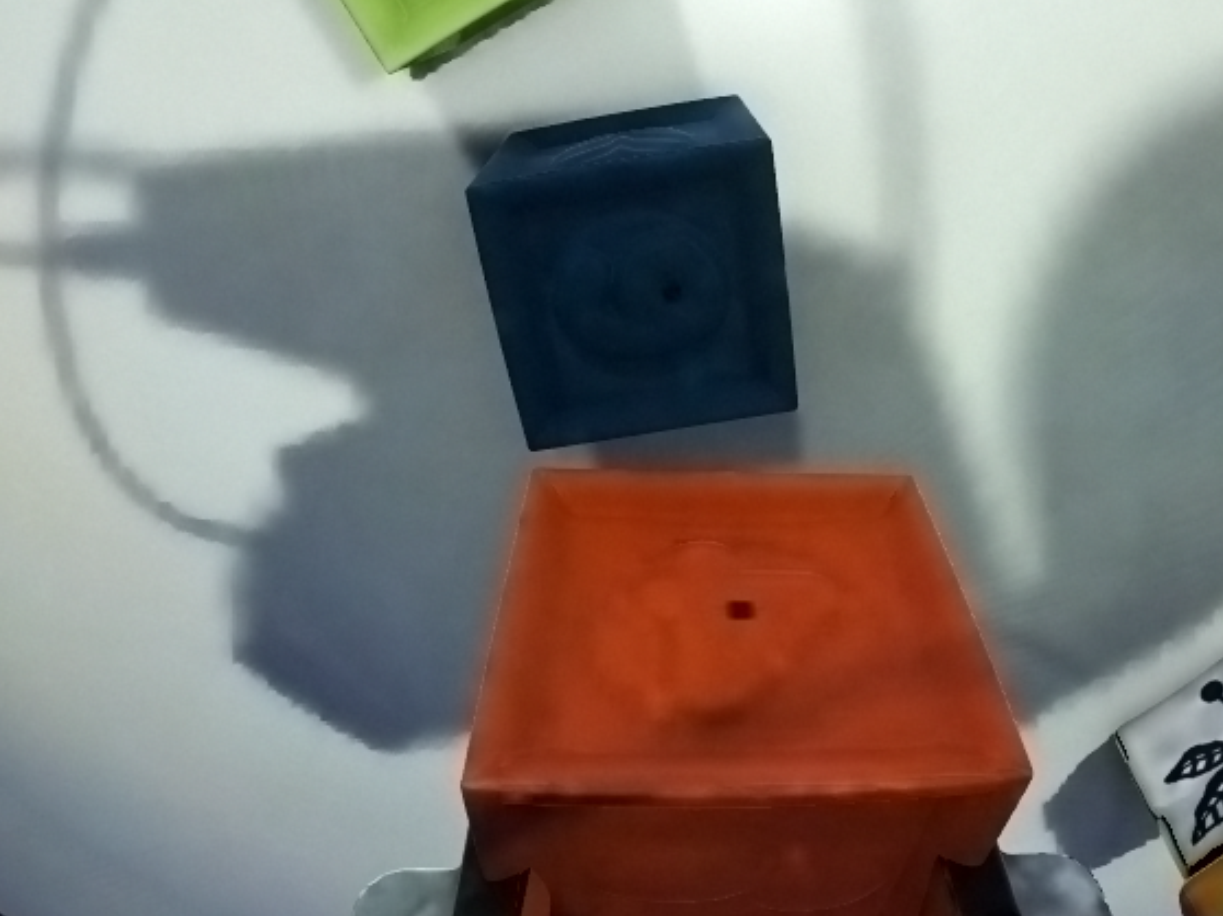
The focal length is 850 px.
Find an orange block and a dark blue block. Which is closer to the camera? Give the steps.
Orange block: pixel (669, 660), depth: about 8.8 cm
Dark blue block: pixel (614, 314), depth: about 15.7 cm
Depths: 8.8 < 15.7
Closer to the camera: orange block
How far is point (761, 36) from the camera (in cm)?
17.8
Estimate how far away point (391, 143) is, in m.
0.19
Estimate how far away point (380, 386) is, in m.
0.22
